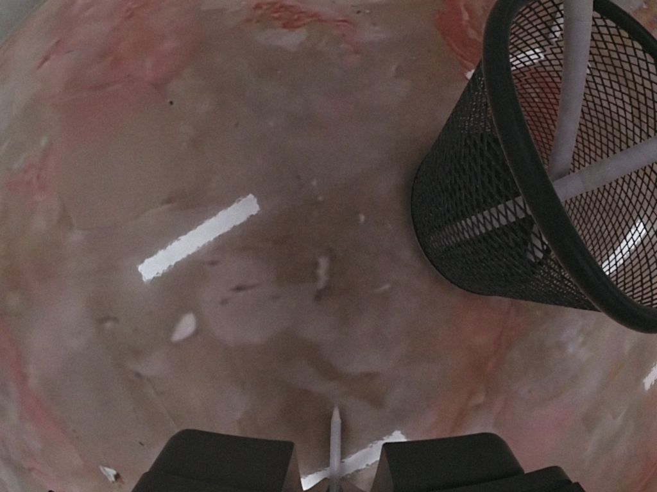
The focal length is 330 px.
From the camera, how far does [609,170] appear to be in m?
0.069

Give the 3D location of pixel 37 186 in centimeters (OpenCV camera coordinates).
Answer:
(-18.4, -3.8, 14.6)

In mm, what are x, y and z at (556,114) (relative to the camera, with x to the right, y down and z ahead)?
(92, -53, 102)

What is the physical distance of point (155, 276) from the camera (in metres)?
0.138

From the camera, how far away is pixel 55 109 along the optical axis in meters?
0.152

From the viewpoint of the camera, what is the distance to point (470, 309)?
0.436ft

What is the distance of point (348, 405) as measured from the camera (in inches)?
5.10

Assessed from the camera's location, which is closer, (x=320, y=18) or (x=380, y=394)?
(x=380, y=394)

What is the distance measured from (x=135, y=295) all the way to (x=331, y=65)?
150 mm

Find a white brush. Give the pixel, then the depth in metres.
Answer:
[336, 476], 0.120 metres

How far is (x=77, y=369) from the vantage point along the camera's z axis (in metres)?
0.133

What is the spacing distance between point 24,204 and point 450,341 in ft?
0.853

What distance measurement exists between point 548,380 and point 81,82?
328mm

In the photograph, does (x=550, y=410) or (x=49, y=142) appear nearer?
(x=550, y=410)

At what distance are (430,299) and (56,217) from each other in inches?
8.14

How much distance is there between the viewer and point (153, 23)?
156 mm

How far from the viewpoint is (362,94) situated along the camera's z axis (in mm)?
145

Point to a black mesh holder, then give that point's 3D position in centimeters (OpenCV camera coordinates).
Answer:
(448, 194), at (3.3, -1.4, 8.5)
